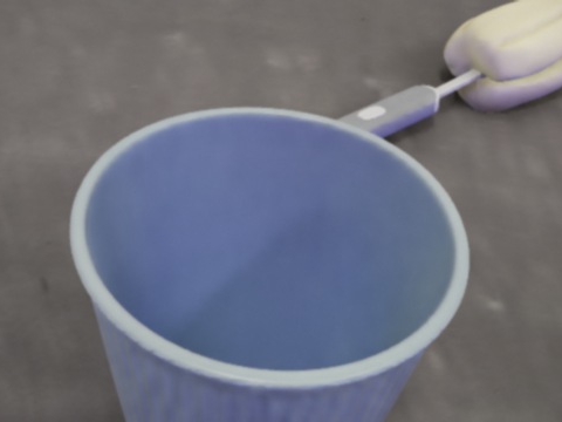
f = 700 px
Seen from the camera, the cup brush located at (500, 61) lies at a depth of 0.363 meters.
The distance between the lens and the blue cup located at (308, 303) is 0.207 meters.
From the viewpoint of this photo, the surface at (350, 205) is 0.183 meters away.
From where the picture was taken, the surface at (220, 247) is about 0.198 meters away.
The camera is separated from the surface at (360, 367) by 0.119 meters.
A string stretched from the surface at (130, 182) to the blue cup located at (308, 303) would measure 0.069 meters.
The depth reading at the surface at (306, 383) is 0.116 meters.
